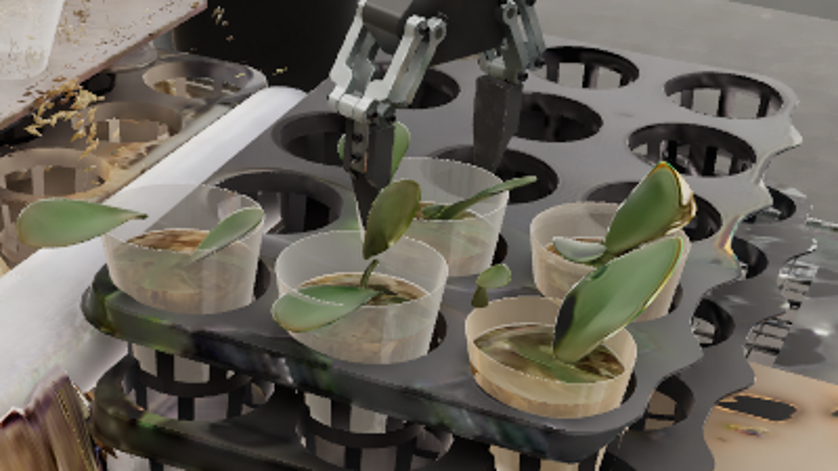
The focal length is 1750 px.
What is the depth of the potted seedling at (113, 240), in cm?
79.9
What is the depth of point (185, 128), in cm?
107.2
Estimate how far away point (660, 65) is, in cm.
111.8
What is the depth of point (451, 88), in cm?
107.7
